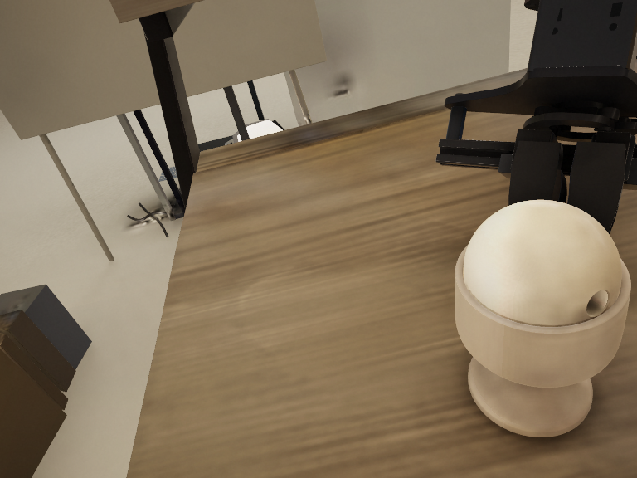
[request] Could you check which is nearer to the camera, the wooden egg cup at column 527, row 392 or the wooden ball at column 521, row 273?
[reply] wooden ball
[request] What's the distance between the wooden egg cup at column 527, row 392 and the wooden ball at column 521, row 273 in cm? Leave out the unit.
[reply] 5.9
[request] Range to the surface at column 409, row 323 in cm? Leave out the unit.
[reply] 20.5
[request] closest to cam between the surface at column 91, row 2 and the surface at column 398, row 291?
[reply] surface at column 398, row 291
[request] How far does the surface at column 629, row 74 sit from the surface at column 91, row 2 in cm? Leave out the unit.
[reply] 131.3
